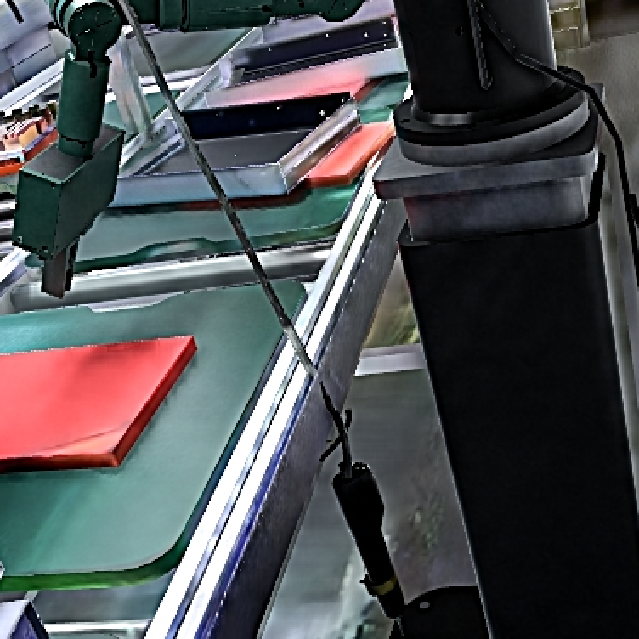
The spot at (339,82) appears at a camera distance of 191.0 centimetres.
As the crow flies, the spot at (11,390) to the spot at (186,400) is 20.8 centimetres.
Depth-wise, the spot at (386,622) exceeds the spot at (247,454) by 85.6 centimetres.
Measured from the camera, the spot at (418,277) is 73.7 centimetres away.
